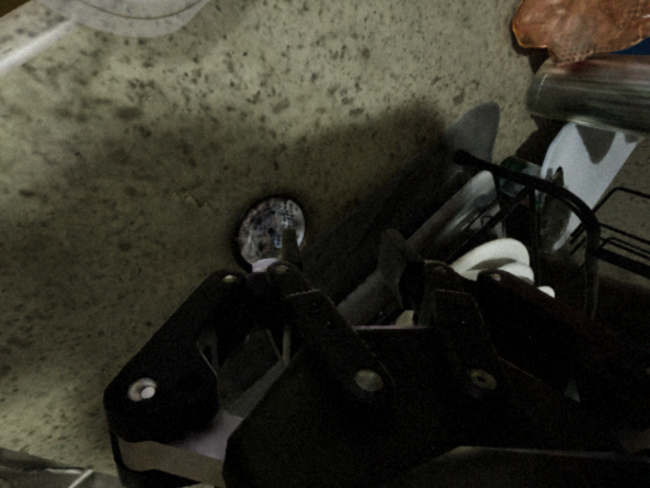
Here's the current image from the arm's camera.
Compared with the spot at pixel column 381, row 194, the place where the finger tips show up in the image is lower.
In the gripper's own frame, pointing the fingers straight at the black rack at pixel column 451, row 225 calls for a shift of 162 millimeters right and 70 millimeters down.
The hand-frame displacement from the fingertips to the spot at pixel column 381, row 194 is 80 millimeters right, 32 millimeters down and 180 millimeters forward.
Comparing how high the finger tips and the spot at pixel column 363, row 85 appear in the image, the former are lower.
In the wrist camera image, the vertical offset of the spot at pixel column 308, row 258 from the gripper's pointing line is 88 millimeters down.
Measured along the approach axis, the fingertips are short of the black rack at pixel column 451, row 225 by 184 millimeters.
